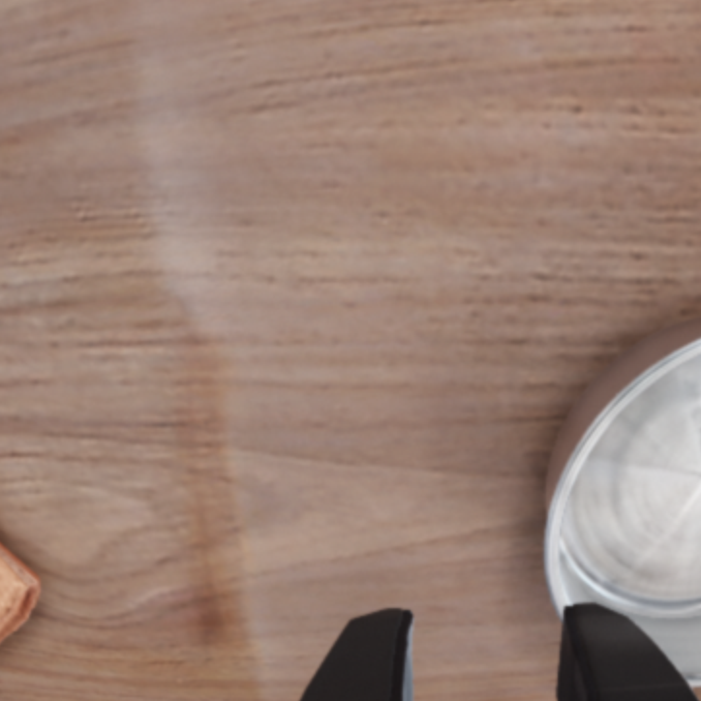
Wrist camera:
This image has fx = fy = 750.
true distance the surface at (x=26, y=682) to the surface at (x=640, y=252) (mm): 228
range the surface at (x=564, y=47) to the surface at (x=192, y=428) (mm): 127
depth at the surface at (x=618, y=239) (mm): 163
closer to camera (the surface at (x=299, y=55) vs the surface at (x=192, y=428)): surface at (x=299, y=55)
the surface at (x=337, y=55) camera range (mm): 157
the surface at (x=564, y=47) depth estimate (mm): 152
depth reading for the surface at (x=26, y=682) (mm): 217
